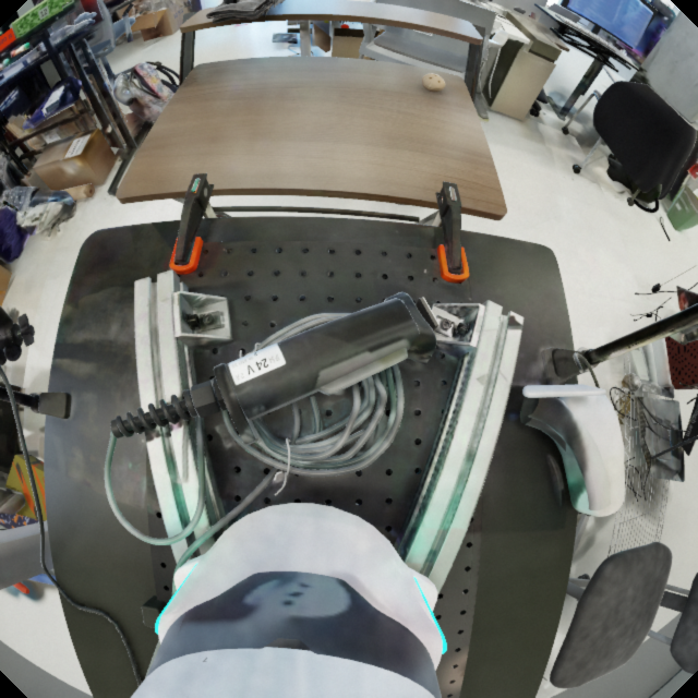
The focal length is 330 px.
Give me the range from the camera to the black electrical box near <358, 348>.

approx. 22.5 centimetres

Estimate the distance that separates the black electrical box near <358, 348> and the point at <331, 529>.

approx. 12.0 centimetres

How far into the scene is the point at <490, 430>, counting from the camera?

approx. 23.3 centimetres

